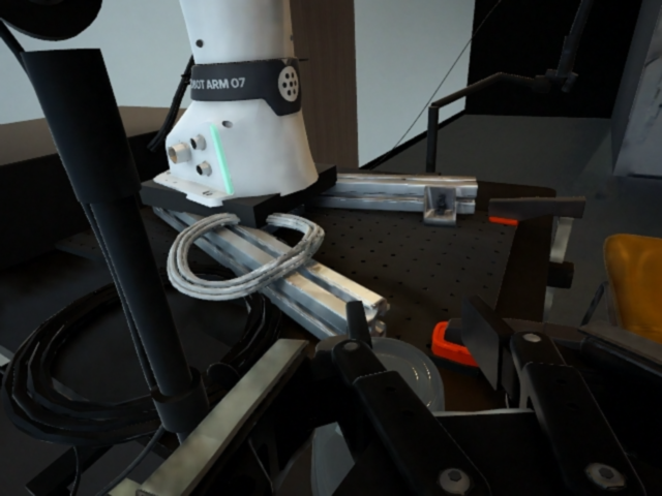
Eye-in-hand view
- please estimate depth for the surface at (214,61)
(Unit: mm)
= 382
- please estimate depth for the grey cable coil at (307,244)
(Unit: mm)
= 336
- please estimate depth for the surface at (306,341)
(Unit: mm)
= 116
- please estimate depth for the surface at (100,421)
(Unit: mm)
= 245
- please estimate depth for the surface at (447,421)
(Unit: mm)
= 89
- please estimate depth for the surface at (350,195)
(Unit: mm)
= 548
